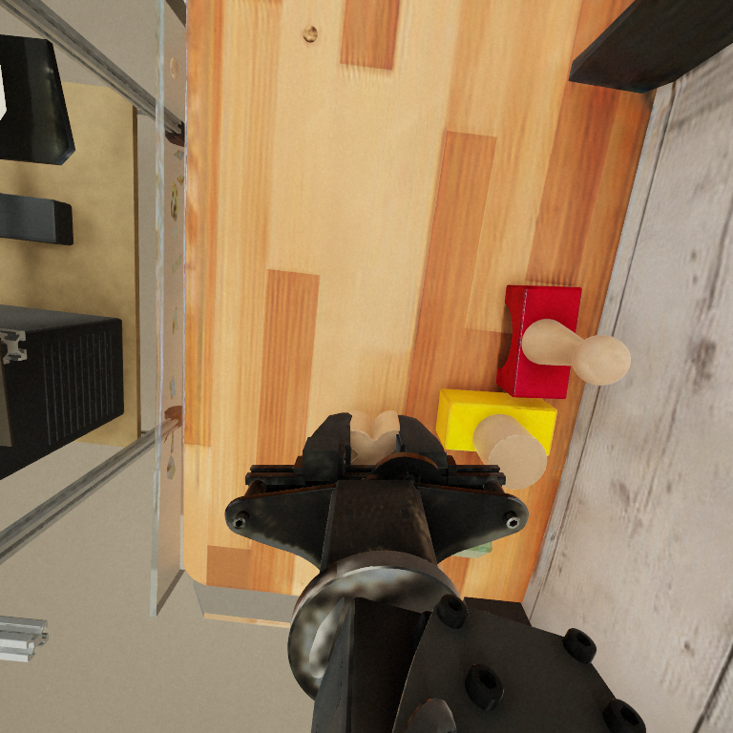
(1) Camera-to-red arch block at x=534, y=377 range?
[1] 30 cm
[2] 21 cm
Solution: 2
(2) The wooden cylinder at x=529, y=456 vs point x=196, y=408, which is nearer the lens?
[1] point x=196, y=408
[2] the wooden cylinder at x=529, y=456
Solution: 2
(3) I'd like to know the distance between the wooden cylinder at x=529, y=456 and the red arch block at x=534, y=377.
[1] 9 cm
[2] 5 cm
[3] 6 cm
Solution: 2
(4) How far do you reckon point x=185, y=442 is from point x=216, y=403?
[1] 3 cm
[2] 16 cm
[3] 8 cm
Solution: 1
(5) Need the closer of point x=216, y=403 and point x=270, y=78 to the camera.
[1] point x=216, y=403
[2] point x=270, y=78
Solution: 2
